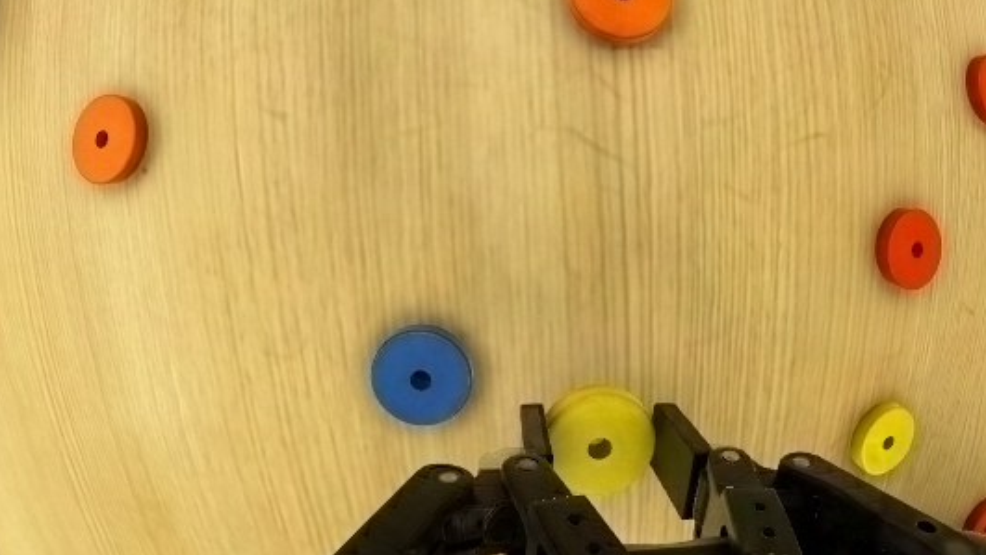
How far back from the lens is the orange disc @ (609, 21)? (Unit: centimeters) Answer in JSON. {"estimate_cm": 16}
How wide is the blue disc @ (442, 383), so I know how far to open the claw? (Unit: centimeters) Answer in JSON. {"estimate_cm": 4}
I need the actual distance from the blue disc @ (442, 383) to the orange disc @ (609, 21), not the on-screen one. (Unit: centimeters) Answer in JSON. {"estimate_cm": 14}
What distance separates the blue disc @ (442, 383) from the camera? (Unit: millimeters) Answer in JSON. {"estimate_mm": 191}
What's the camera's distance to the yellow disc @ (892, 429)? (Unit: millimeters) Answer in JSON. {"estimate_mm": 213}
